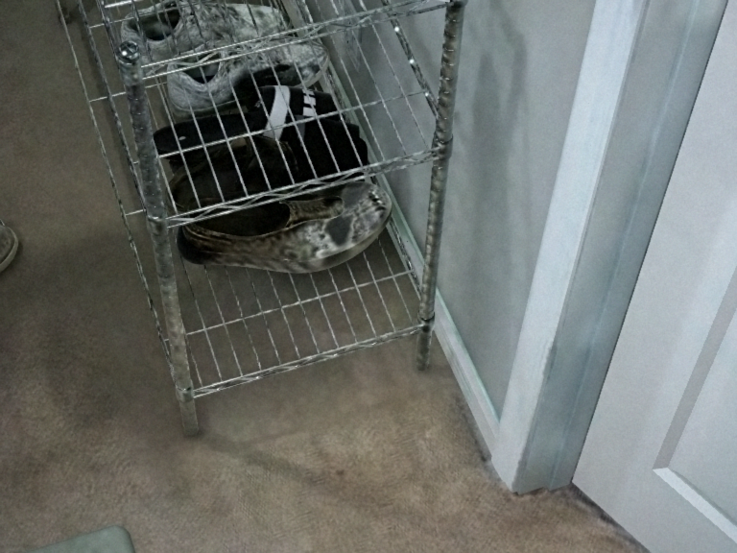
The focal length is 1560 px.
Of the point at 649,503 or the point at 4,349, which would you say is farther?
the point at 4,349

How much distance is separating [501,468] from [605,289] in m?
0.530

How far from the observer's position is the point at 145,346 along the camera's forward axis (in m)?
2.483

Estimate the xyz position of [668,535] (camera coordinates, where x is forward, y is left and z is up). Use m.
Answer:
(2.228, -0.428, -0.369)

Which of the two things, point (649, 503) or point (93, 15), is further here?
point (93, 15)

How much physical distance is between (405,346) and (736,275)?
0.846 meters

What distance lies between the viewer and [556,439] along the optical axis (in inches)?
88.22

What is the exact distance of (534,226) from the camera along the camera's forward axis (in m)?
1.954

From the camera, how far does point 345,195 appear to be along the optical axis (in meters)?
2.361

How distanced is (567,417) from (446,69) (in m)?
0.582

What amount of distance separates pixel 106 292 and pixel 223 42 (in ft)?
1.459

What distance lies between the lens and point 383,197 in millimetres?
2370

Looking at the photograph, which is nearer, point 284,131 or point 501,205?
point 501,205

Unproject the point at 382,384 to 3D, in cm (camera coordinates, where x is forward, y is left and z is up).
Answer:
(246.0, -2.2, -17.0)

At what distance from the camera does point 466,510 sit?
2347 mm

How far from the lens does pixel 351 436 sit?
2408 mm

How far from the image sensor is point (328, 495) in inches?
92.60

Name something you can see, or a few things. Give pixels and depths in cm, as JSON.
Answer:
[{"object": "metal wire shoe rack", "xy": [141, 126], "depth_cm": 175.8}]
